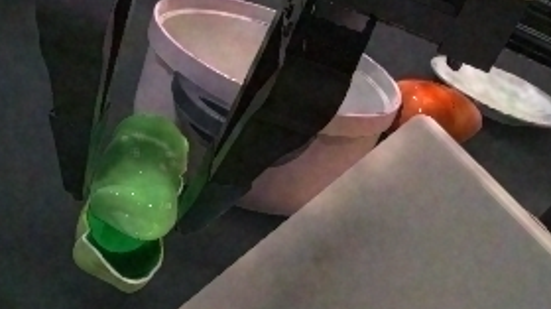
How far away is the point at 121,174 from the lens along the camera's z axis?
0.266m

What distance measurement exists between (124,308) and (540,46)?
59.4cm

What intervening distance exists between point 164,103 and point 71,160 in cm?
12.0

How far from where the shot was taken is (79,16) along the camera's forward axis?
24.0cm

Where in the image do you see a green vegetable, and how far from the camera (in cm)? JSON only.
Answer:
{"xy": [150, 158], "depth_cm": 27.6}

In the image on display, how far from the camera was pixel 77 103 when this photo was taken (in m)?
0.265

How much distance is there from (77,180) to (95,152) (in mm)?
11

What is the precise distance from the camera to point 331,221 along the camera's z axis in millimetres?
168

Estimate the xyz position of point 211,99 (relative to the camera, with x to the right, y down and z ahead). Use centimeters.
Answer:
(-2.5, -2.1, 37.4)

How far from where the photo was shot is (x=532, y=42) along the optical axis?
825 millimetres

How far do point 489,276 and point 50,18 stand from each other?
0.465 feet

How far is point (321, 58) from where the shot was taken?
9.95 inches

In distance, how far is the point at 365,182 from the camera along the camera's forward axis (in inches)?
6.66

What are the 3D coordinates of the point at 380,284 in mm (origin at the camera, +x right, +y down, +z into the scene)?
(17, 21, 154)

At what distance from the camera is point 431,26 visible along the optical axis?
0.249 metres
